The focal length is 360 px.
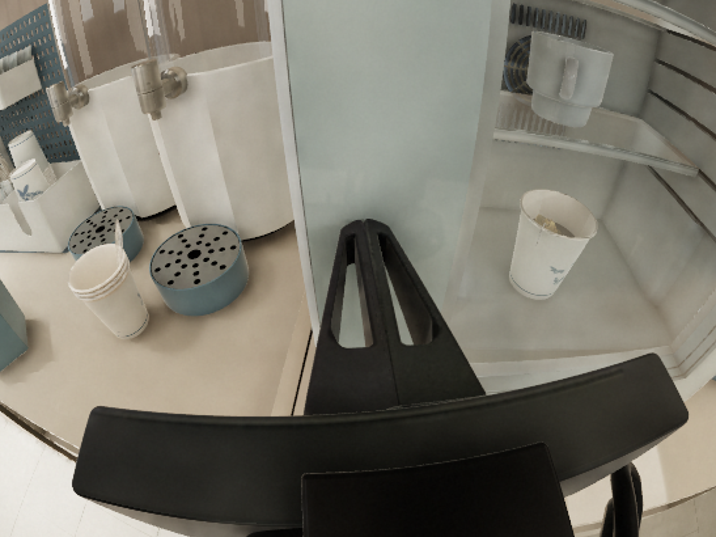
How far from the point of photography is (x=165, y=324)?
0.371 m

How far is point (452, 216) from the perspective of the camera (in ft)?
0.385

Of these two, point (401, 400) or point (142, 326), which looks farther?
point (142, 326)

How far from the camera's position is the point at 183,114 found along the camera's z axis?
341 mm

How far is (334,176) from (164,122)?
0.346 m

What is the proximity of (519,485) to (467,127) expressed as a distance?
0.300ft

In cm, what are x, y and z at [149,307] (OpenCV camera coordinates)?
(-25.3, 5.0, 38.8)

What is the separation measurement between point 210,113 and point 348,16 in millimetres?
309

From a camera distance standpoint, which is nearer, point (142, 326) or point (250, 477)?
point (250, 477)

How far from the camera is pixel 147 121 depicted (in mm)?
413

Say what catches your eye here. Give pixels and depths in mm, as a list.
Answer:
- blue round drip tray [215, 253]: 390 mm

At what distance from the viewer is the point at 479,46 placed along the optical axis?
78mm

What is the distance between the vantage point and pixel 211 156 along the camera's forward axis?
1.218 feet

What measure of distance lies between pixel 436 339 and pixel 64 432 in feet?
1.315

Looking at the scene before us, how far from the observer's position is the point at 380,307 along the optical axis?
8.3cm

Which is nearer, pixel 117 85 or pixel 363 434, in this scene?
pixel 363 434

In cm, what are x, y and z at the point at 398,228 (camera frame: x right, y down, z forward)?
(1.4, -1.4, 12.2)

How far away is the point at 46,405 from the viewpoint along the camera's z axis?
276mm
